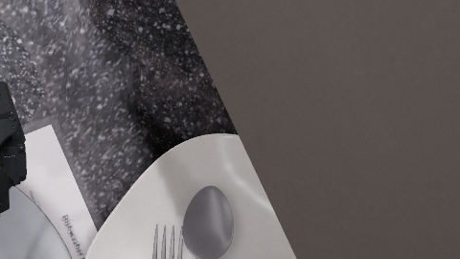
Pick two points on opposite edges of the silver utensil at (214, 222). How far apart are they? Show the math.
True span ≈ 3.9 cm
Edges: (183, 222), (233, 222)
Apparent span = 233 - 183 = 50 px
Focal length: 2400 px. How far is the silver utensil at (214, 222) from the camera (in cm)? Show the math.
Distance = focal length × true span / apparent span = 2400 × 3.9 / 50 = 187.2 cm
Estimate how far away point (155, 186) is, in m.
1.841
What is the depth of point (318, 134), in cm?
112.6
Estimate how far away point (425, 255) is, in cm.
102.8
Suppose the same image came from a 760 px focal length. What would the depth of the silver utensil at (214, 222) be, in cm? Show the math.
Distance = focal length × true span / apparent span = 760 × 3.9 / 50 = 59.3 cm
